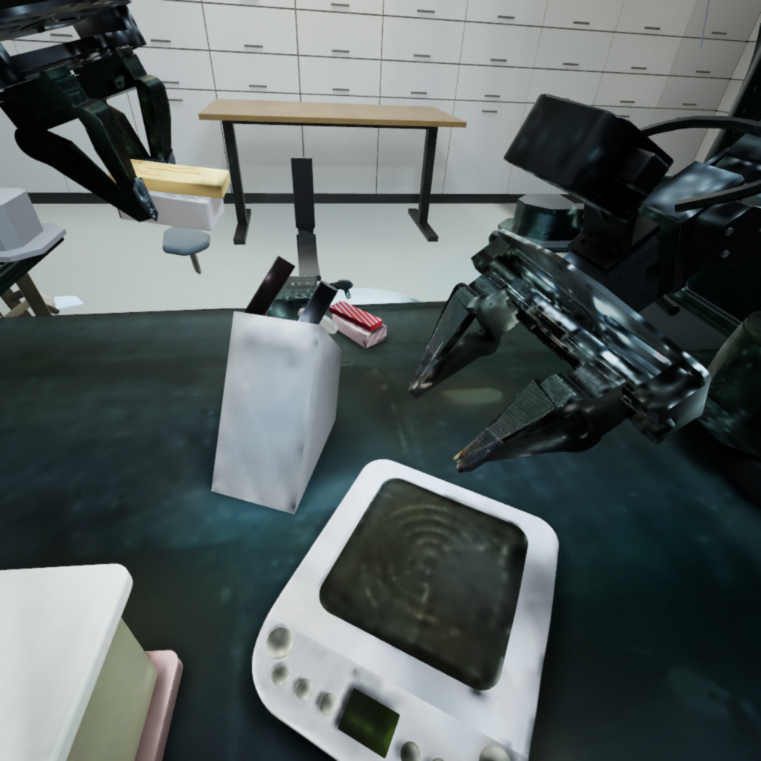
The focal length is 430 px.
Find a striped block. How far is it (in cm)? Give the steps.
Pixel: (366, 323)
Endpoints: (330, 311), (385, 339)
Size in pixels = √((385 - 330)² + (339 - 311)²) = 62 px
Actual size ≈ 8.3 cm
Distance = focal length × actual size / size in pixels = 430 × 8.3 / 62 = 57.6 cm
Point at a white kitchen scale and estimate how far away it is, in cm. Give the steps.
Pixel: (415, 652)
Endpoints: (278, 597), (547, 638)
Size in pixels = √((547 - 278)² + (638 - 597)²) = 272 px
Actual size ≈ 16.3 cm
Distance = focal length × actual size / size in pixels = 430 × 16.3 / 272 = 25.8 cm
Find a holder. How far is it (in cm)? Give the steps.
Pixel: (280, 357)
Endpoints: (266, 506), (290, 320)
Size in pixels = √((290 - 266)² + (506 - 320)²) = 188 px
Actual size ≈ 15.3 cm
Distance = focal length × actual size / size in pixels = 430 × 15.3 / 188 = 35.0 cm
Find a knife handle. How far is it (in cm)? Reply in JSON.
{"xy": [275, 273], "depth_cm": 34.4}
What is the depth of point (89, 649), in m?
0.168
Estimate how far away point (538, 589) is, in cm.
27.6
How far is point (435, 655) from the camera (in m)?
0.243
